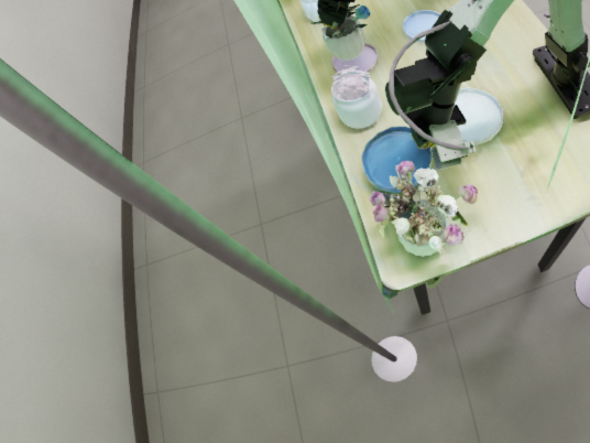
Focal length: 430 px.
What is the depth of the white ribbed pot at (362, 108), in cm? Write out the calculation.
Actual size: about 9.8 cm
Edges: (333, 105), (377, 90)
Apparent size = sqrt((377 - 333)^2 + (105 - 90)^2) = 46 px
Distance from the camera = focal length * actual size / apparent size = 430 * 9.8 / 46 = 91.6 cm
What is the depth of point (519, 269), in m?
1.329
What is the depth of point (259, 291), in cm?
169.3
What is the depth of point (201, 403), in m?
1.597
